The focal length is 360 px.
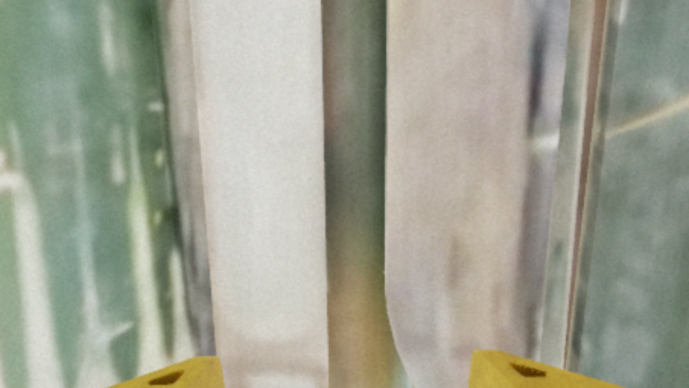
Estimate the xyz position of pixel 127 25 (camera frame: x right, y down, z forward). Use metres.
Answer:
(-0.070, -0.055, 0.114)

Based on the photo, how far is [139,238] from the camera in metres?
0.122

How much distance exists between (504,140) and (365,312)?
81 millimetres

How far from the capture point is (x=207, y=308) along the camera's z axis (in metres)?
0.135

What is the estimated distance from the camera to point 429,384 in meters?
0.132

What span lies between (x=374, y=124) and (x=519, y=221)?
5.9 centimetres

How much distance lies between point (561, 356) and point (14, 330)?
19.1 centimetres

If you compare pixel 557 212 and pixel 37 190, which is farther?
pixel 557 212

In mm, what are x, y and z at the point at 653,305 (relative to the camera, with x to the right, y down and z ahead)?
(107, 38, 129)

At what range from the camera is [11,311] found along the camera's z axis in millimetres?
108

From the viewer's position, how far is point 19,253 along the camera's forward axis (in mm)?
106

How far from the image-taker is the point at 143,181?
0.122m

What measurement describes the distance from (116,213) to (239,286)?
0.047 m

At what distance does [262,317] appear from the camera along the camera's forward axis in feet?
0.418

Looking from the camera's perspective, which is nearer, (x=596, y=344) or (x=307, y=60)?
(x=307, y=60)

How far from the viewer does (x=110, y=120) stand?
0.113 m

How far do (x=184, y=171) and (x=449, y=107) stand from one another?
9.3 centimetres

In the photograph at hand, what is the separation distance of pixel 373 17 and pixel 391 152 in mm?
46

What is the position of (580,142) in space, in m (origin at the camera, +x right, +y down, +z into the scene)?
(0.083, -0.018, 0.129)

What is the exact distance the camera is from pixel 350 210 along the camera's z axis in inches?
5.26

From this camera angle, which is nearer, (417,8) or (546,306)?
(417,8)
